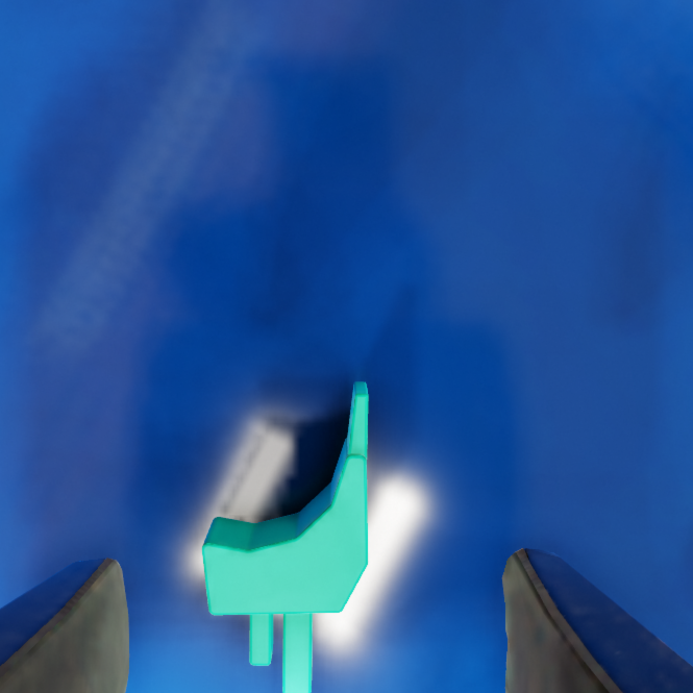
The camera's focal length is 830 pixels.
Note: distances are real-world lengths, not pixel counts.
dist the spot at x=75, y=376 to the spot at x=632, y=280: 76 mm.
measured depth of the spot at x=679, y=352: 112 mm.
distance between the spot at x=472, y=278 and the spot at x=609, y=279: 18 mm.
the spot at x=472, y=278 range from camera: 111 mm.
range the spot at x=516, y=191 to the spot at x=127, y=414: 60 mm.
